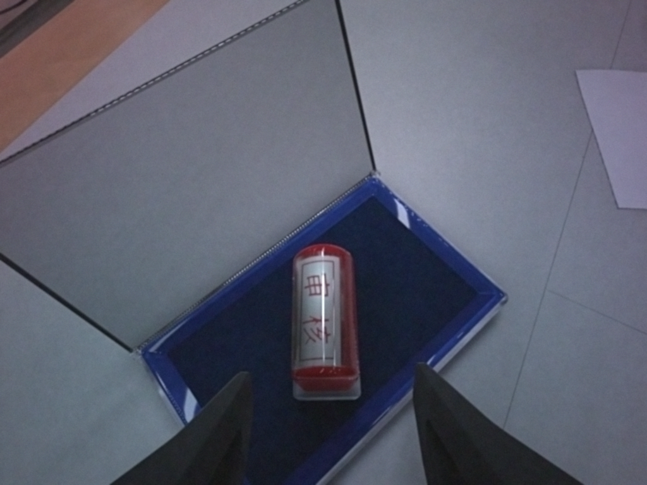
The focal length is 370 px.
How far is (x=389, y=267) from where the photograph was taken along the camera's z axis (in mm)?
167

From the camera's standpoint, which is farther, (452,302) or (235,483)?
(452,302)

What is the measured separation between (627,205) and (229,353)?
0.212 m

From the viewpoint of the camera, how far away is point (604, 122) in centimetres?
21.9

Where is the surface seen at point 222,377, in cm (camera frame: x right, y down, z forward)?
(-4.0, 5.4, 14.8)

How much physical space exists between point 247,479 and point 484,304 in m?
0.115

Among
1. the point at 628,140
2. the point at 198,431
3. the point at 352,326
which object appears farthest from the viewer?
the point at 628,140

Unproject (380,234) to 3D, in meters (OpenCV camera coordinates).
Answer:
(0.027, -0.004, 0.174)

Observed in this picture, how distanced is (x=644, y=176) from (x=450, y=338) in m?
0.152

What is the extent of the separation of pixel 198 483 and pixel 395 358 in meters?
0.096

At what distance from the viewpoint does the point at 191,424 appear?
0.260ft

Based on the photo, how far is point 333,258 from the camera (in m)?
0.111

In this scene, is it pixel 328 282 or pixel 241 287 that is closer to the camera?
pixel 328 282

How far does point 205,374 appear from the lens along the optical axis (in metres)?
0.149

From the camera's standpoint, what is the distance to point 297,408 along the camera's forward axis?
14.3 cm

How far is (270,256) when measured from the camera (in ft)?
0.558

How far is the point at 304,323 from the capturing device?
0.344ft

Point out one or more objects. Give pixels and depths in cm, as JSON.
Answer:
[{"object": "red stamp", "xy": [316, 355], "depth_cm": 9.9}]
